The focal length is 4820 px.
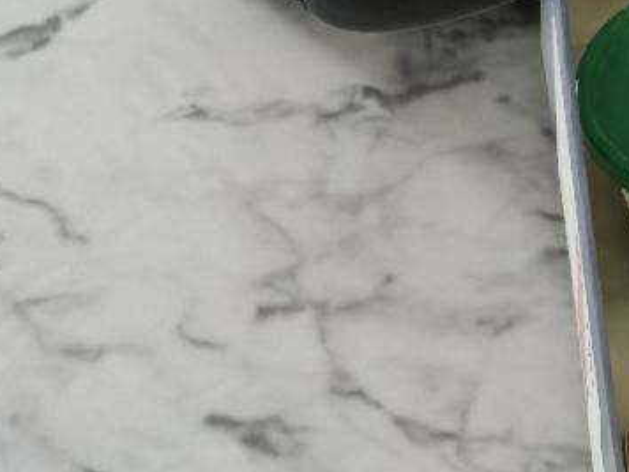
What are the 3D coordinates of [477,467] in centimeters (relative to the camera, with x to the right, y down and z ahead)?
(4.9, 7.0, 145.1)

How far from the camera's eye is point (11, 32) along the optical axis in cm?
157.3

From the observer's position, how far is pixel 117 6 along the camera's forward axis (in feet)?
5.177

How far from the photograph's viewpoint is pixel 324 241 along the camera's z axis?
1510mm

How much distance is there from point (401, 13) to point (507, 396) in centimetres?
13.5

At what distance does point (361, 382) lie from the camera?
147.4cm

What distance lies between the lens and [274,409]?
146.9 cm

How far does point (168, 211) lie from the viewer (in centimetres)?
152.1

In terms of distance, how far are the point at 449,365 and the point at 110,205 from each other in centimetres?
12.5

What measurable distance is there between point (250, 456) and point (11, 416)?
7.5cm

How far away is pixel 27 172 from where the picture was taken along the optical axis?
5.032ft

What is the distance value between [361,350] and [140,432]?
73mm

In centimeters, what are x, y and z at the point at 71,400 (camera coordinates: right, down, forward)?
(-7.4, 5.0, 147.4)

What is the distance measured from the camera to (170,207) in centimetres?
152.2

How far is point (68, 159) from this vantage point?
5.040 ft

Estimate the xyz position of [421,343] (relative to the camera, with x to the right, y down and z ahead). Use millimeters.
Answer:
(33, 33, 1482)
